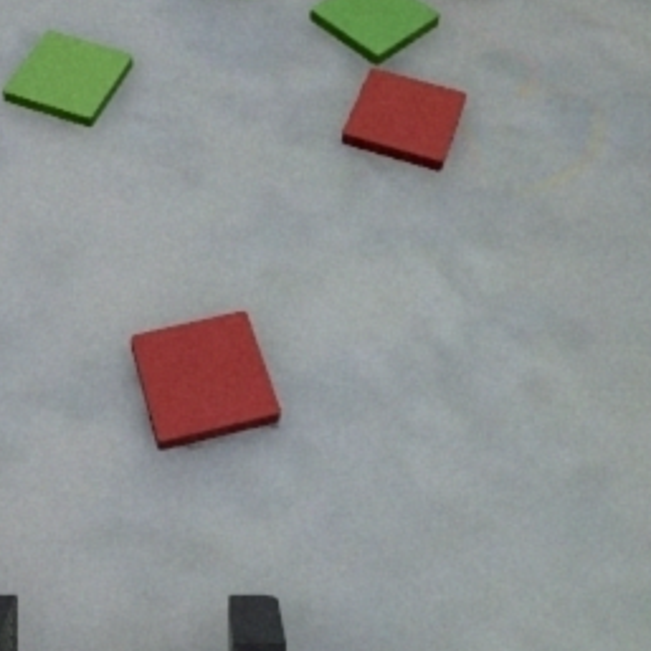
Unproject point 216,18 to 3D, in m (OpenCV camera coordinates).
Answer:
(-0.030, -0.085, 0.299)

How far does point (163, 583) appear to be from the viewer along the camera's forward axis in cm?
21.1

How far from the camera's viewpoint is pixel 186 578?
21.2 cm

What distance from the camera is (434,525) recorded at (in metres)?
0.22

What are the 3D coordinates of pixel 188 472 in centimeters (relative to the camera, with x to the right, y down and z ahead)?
(-2.7, 2.8, 22.4)

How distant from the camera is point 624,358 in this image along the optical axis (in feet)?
0.81

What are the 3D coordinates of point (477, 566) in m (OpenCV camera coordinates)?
(0.027, 0.043, 0.220)

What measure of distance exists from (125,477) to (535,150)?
5.15 inches

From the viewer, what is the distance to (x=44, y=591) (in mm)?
208

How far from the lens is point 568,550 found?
0.22m

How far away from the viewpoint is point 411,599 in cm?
21.5

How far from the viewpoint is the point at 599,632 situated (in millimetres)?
216

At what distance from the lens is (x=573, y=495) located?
0.23m
